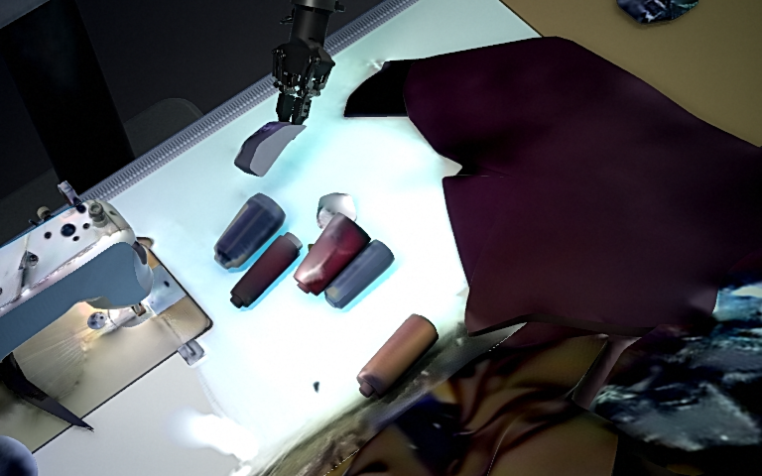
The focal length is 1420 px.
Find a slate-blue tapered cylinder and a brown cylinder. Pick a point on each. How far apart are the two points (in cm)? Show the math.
Slate-blue tapered cylinder: at (369, 270), depth ≈ 190.6 cm
Brown cylinder: at (411, 348), depth ≈ 182.9 cm
Gap across the image ≈ 11.3 cm
Depth gap = 190.6 − 182.9 = 7.7 cm
Straight-line distance = √(gap across the image² + depth gap²) = √(11.3² + 7.7²) = 13.7 cm
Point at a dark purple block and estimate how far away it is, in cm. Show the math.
Position in the image: (252, 159)
Edge pixels: (255, 132), (279, 153)
Size in the image = √((279 − 255)² + (153 − 132)²) = 32 px
Real size ≈ 4.5 cm
Depth = focal length × real size ÷ size in the image = 1420 × 4.5 ÷ 32 = 199.7 cm
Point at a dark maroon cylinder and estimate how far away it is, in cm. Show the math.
Position in the image: (257, 281)
Edge pixels: (231, 303), (297, 237)
Size in the image = √((297 − 231)² + (303 − 237)²) = 93 px
Real size ≈ 12.8 cm
Depth = focal length × real size ÷ size in the image = 1420 × 12.8 ÷ 93 = 195.4 cm
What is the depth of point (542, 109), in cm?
204.3
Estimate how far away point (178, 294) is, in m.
1.949
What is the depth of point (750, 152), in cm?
197.8
